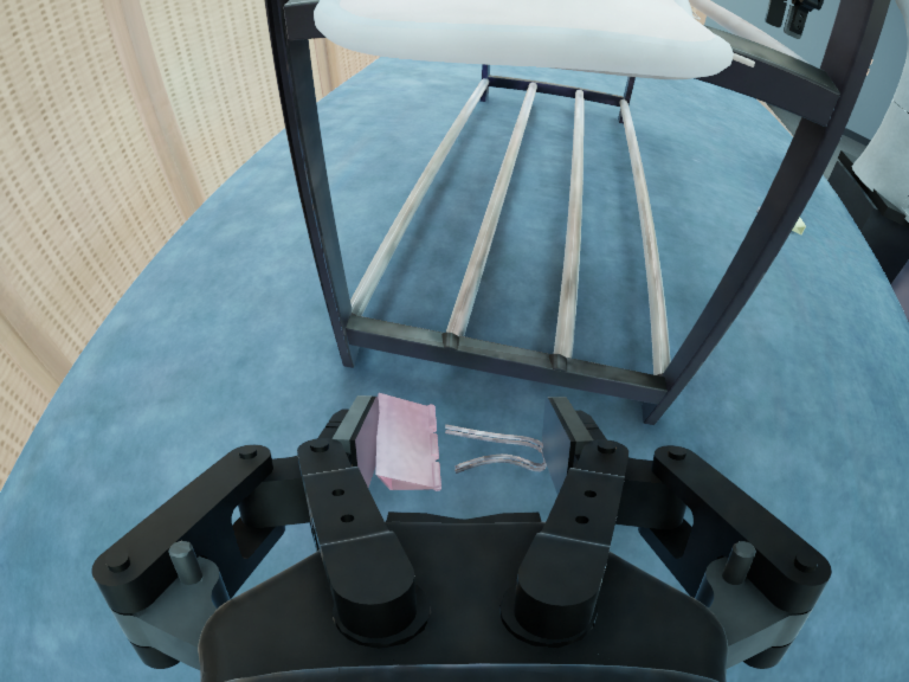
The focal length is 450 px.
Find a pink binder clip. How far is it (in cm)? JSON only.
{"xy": [407, 465], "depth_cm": 14.7}
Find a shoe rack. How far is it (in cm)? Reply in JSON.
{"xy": [786, 70], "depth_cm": 8.5}
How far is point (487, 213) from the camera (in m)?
0.299
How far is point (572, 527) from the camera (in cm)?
7.1
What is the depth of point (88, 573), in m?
0.168
